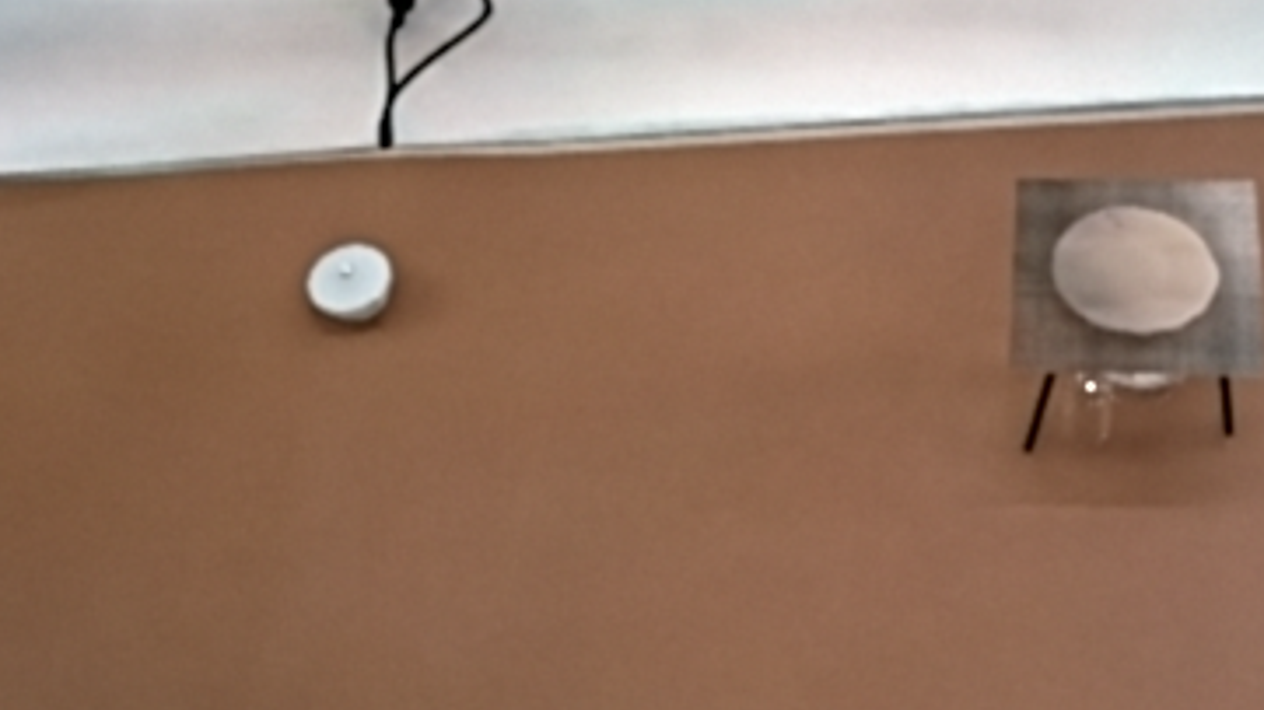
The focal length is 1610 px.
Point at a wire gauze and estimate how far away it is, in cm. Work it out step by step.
Location: (1083, 316)
Edges: (1012, 274), (1259, 279)
Size in pixels = √((1259 − 1012)² + (279 − 274)²) = 247 px
Physical size ≈ 12.5 cm
Distance = focal length × physical size / size in pixels = 1610 × 12.5 / 247 = 81.5 cm
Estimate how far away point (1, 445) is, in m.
1.002
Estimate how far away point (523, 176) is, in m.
1.076
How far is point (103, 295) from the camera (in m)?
1.060
